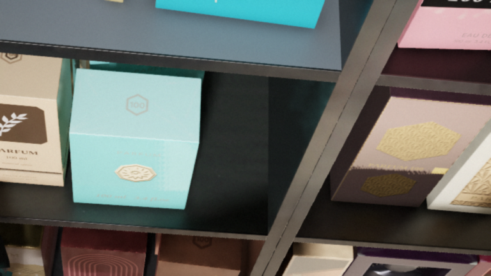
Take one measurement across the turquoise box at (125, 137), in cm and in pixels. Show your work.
Real size ≈ 9.7 cm
Endpoints: (69, 134), (198, 143)
Apparent size = √((198 - 69)² + (143 - 134)²) = 129 px
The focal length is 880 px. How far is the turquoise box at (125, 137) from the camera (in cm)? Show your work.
Depth = focal length · real size / apparent size = 880 · 9.7 / 129 = 66.2 cm
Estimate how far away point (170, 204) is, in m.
0.774
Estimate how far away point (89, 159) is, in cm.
69.6
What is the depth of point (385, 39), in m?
0.509
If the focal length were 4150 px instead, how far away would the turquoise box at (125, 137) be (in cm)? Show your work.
Depth = focal length · real size / apparent size = 4150 · 9.7 / 129 = 312.1 cm
